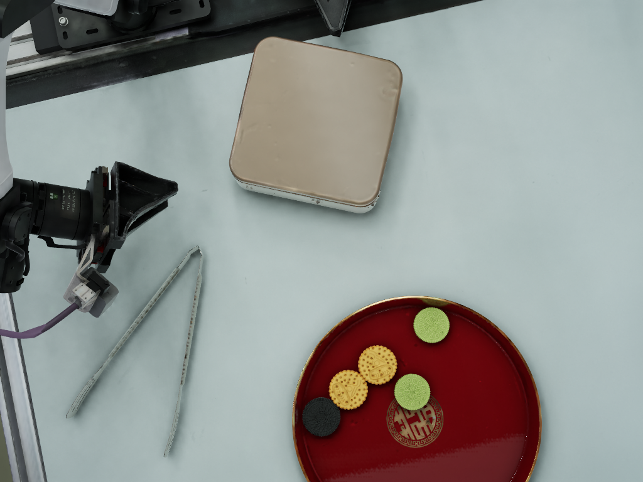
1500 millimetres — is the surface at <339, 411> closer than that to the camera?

Yes.

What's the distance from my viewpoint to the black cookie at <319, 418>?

Roughly 1094 millimetres.

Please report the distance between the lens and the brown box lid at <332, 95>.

Roughly 1085 millimetres.

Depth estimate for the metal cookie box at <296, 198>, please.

Roughly 1116 millimetres.

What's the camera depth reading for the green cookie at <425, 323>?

Roughly 1105 millimetres.

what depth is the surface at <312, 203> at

Roughly 1134 millimetres.

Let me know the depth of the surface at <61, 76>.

Roughly 1182 millimetres.

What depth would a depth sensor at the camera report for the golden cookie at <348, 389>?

Roughly 1095 millimetres.

